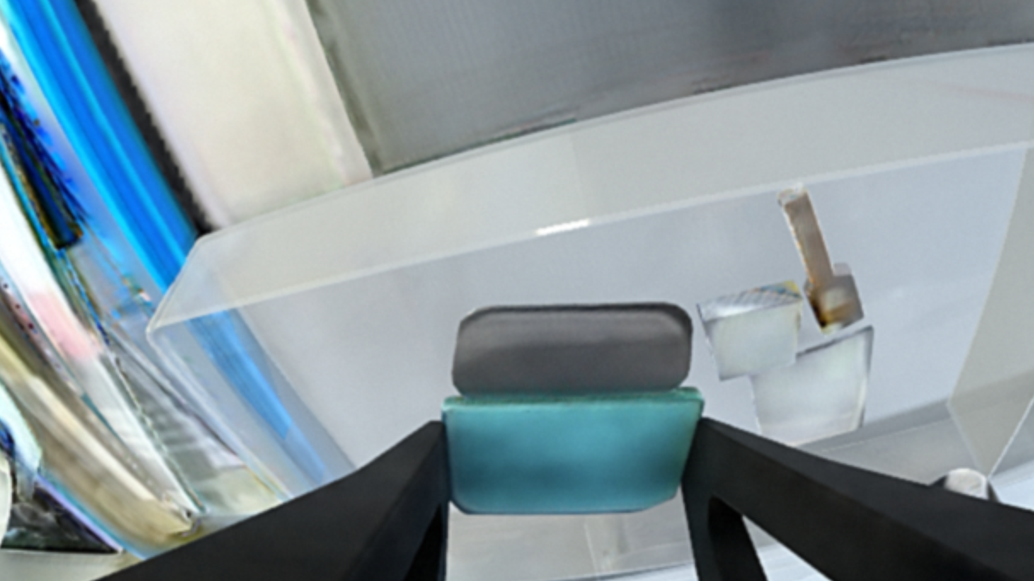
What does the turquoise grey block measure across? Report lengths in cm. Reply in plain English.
The span of the turquoise grey block from edge to edge is 4.1 cm.
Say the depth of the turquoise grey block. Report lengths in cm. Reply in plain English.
The turquoise grey block sits 9.6 cm from the camera.
